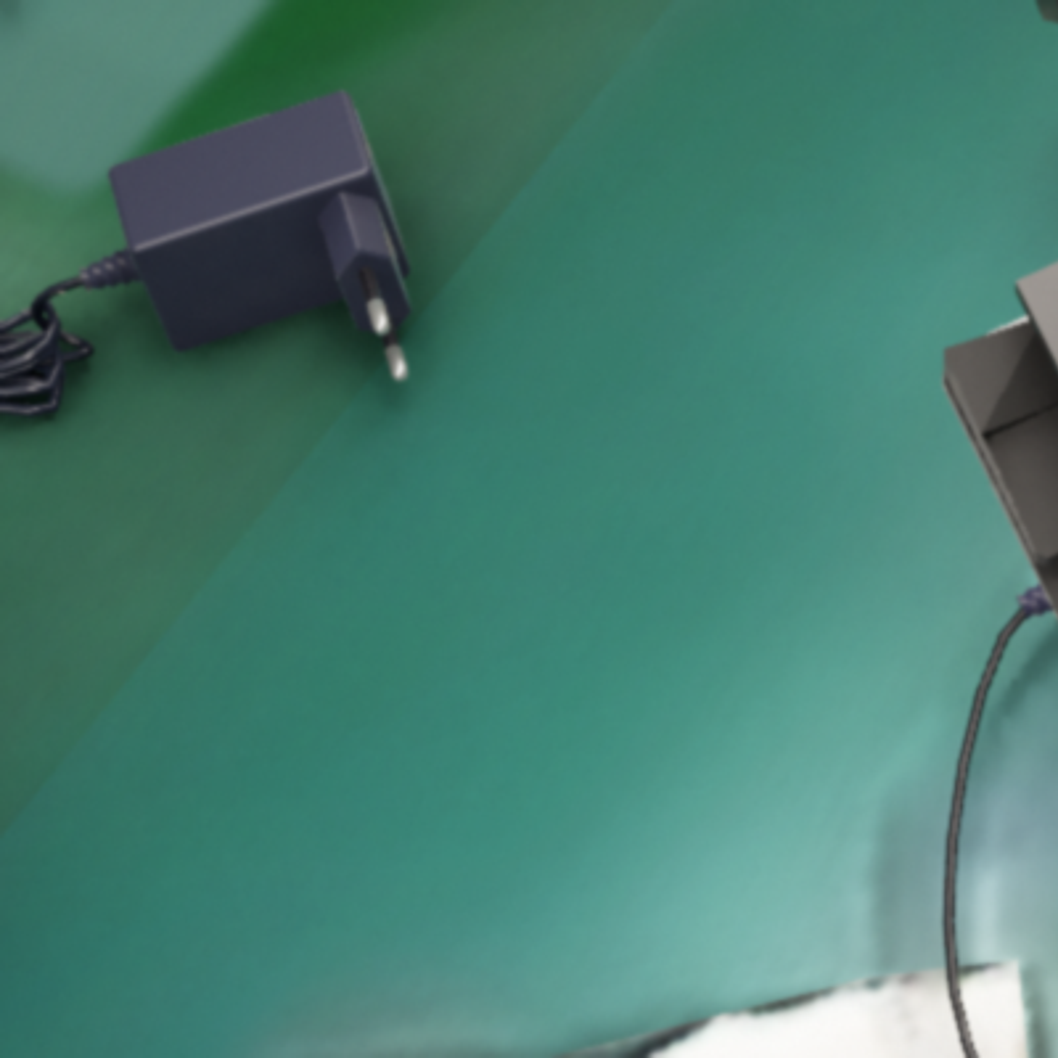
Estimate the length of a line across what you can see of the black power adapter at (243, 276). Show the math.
Physical size ≈ 6.0 cm
Opposite edges: (154, 305), (396, 227)
Size in the image = √((396 − 154)² + (305 − 227)²) = 254 px
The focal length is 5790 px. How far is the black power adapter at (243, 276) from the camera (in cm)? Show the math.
Depth = focal length × physical size / size in the image = 5790 × 6.0 / 254 = 136.8 cm
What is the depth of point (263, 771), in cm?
131.2
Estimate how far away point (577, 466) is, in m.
1.345
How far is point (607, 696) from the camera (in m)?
1.308
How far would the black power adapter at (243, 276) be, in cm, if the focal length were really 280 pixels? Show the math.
Depth = focal length × physical size / size in the image = 280 × 6.0 / 254 = 6.6 cm
